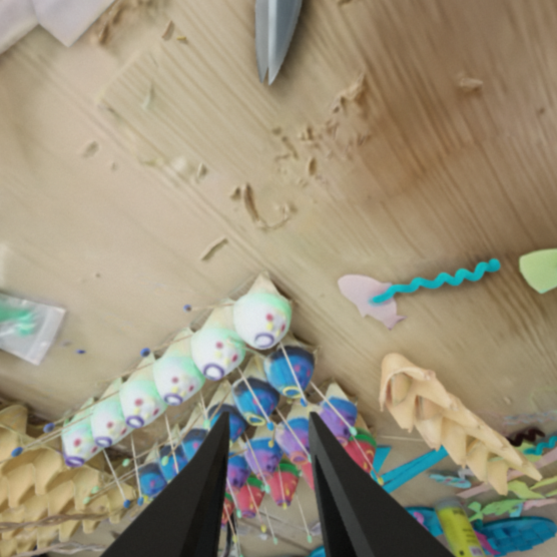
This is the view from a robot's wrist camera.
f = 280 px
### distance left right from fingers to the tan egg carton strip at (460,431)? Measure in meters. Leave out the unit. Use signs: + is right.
+0.204

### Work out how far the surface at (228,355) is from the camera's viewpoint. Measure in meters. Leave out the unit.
0.208

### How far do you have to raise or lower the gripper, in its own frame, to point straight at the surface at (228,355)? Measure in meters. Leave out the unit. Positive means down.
+0.026

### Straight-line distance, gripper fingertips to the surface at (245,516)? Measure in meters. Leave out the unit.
0.315

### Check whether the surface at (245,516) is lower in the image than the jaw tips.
yes

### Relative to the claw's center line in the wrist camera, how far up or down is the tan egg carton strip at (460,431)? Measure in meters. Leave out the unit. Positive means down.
+0.154

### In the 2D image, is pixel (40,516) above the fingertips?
no

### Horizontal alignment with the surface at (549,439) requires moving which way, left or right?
right

